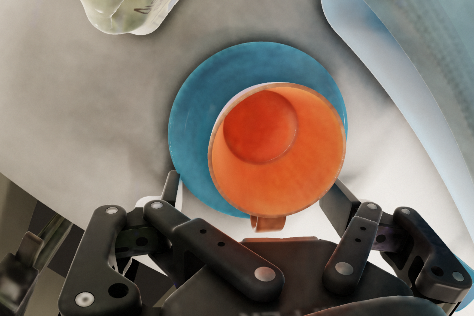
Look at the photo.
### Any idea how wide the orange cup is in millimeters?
58mm

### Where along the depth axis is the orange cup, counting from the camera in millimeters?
150mm

